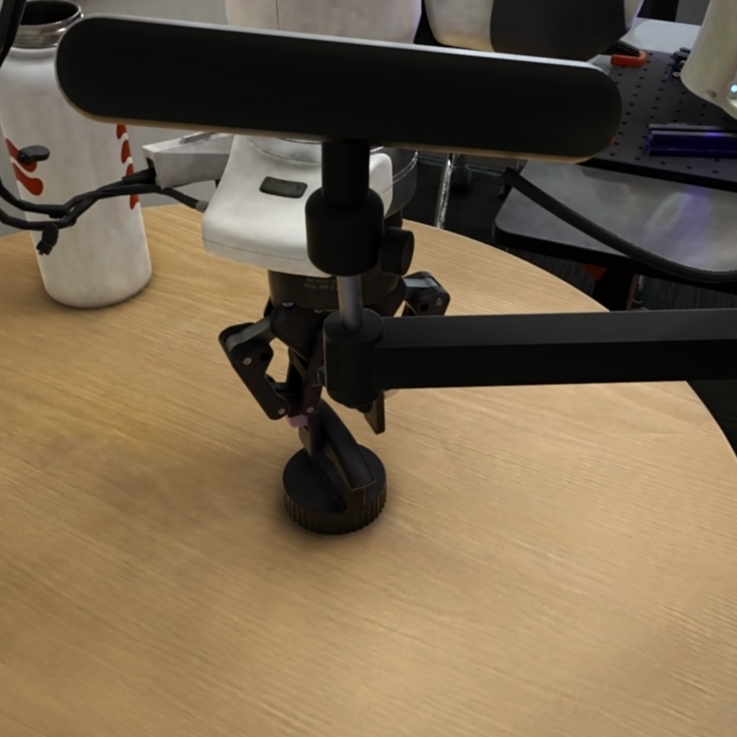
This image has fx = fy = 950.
Input: Next: depth of point column 241, row 318 minus depth of the black bottle lid at column 332, row 508. (Unit: inches) A rough figure will do. Just the number.
Output: 8
Input: camera to the black desk at column 603, row 204 longer than camera to point column 282, row 300?
Output: Yes
Input: What's the depth of point column 458, row 379 in this frame? (Unit: inches) A rough figure will do. Just the number.
Output: 14
Input: Is point column 123, row 618 set back farther from the camera than point column 285, row 203?
Output: Yes
Input: I want to know how far point column 507, row 574 is from the camera. (Unit: inches) A rough figure will do. Just the number.
Output: 23
Input: What depth would a depth sensor at the camera report for point column 523, row 689? (Unit: inches) A rough figure will do. Just the number.
Output: 21
Input: How far apart are point column 458, row 379 and point column 123, row 618 in real space, point to point? (Unit: inches) A rough figure will do. Just the number.
Output: 12
